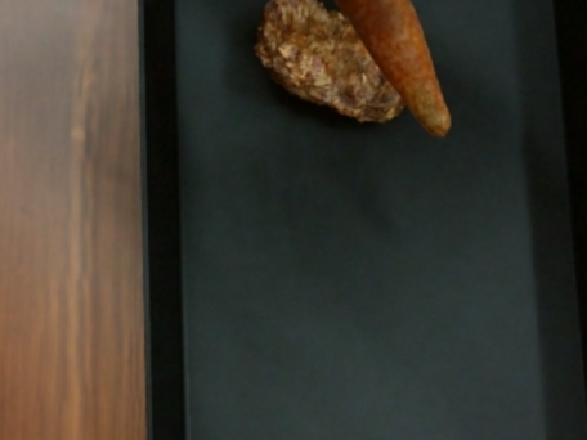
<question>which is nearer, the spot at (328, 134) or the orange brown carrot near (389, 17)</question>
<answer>orange brown carrot near (389, 17)</answer>
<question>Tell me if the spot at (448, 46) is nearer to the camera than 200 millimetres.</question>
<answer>No</answer>
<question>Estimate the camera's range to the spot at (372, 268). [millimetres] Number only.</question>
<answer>416</answer>
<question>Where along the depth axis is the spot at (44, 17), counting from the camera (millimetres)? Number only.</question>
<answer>437</answer>
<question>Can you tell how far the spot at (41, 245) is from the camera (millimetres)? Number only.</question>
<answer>420</answer>
